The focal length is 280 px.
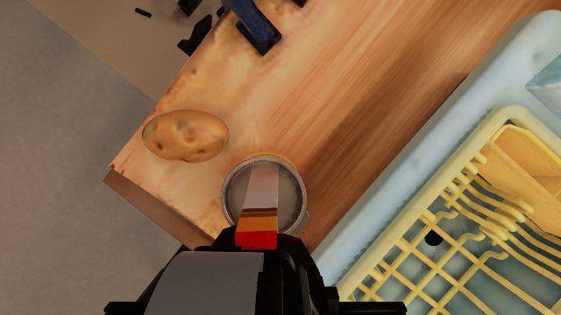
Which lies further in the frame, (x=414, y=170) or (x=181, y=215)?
(x=181, y=215)

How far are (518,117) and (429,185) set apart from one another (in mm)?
63

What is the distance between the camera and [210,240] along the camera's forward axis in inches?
10.95

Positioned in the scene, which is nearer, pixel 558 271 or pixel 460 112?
pixel 460 112

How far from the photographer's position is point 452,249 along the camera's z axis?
0.229 metres

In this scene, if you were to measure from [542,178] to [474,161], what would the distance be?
0.173ft

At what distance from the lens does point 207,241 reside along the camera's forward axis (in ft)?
0.913

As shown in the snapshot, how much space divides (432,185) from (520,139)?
0.204 feet

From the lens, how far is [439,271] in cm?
23.0

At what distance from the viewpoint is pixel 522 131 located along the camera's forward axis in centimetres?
16.5

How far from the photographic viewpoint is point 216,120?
0.723 ft

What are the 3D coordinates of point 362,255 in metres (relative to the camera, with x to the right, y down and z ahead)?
(0.052, 0.062, 0.181)

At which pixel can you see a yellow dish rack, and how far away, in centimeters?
[530,148], 17.3 centimeters

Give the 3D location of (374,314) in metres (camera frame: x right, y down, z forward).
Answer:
(0.031, 0.052, 0.093)

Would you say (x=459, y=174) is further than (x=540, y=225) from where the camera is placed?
No

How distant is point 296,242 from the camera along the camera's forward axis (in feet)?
0.395

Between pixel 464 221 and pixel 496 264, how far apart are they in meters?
0.046

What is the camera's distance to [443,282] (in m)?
0.241
